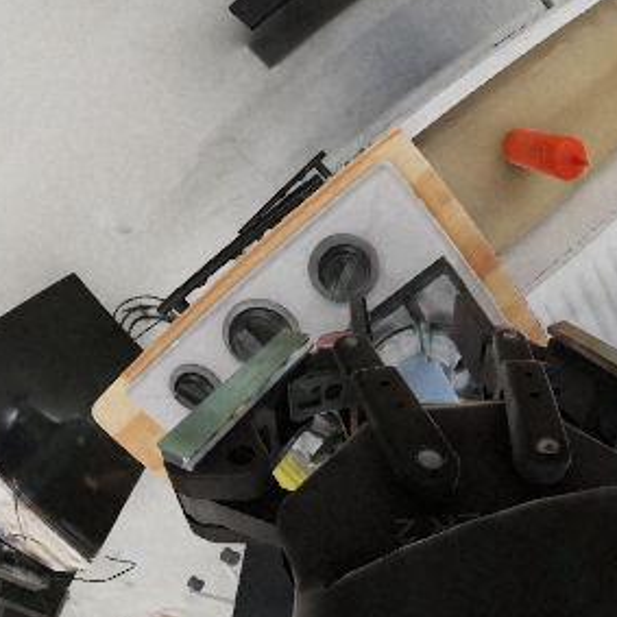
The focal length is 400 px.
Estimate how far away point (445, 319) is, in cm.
28.2
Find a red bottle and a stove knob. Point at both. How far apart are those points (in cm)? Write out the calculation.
Red bottle: at (546, 144), depth ≈ 24.5 cm
Stove knob: at (345, 280), depth ≈ 25.1 cm
Difference across the image ≈ 17.9 cm
Depth difference = 25.1 - 24.5 = 0.6 cm
Total distance = √(difference across the image² + depth difference²) = √(17.9² + 0.6²) = 17.9 cm
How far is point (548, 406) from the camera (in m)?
0.08
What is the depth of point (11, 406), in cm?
57.6
